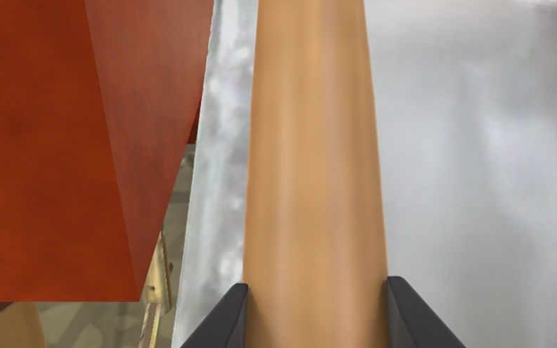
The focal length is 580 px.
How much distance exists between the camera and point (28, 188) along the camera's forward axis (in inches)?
10.90

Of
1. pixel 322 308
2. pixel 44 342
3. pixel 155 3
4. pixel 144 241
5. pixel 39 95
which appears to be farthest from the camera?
pixel 44 342

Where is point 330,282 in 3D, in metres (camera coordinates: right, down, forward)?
(0.009, 0.020, 0.105)

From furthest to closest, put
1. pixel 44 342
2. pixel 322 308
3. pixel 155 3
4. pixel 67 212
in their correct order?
pixel 44 342 > pixel 155 3 > pixel 67 212 > pixel 322 308

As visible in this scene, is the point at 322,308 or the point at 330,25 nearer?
the point at 322,308

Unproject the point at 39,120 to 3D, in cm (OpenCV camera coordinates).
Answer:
(-10.4, -2.3, 25.8)

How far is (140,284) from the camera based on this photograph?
0.31 m

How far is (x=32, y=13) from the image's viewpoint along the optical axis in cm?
23.3

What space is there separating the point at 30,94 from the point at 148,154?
0.09 metres

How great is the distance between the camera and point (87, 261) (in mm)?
299

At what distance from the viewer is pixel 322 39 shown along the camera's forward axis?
0.428 feet

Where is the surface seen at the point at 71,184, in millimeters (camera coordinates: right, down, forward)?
(-96, 5, 275)

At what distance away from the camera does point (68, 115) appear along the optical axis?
0.26 metres

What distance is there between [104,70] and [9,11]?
42mm

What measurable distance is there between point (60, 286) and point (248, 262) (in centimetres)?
22.5

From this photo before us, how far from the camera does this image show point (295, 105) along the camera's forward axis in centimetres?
12.3

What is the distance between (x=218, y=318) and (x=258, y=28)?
0.245 ft

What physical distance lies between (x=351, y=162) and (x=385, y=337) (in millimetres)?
35

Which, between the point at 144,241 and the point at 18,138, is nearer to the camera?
the point at 18,138

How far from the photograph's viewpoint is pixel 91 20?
0.24m

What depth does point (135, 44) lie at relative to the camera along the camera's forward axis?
0.31m

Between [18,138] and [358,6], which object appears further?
[18,138]

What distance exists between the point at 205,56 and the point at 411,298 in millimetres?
506
